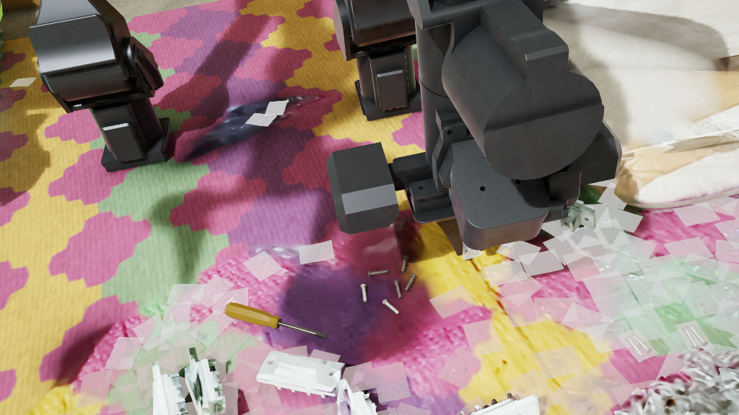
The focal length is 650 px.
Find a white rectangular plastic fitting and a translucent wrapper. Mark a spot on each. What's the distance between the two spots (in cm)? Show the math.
White rectangular plastic fitting: at (283, 368), depth ≈ 42.8 cm
Translucent wrapper: at (696, 266), depth ≈ 47.0 cm
Difference across the image ≈ 29.9 cm
Depth difference = 47.0 - 42.8 = 4.2 cm
Straight-line distance = √(difference across the image² + depth difference²) = √(29.9² + 4.2²) = 30.2 cm
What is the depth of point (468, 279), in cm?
49.1
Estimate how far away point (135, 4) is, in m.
0.967
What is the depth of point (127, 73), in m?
0.573
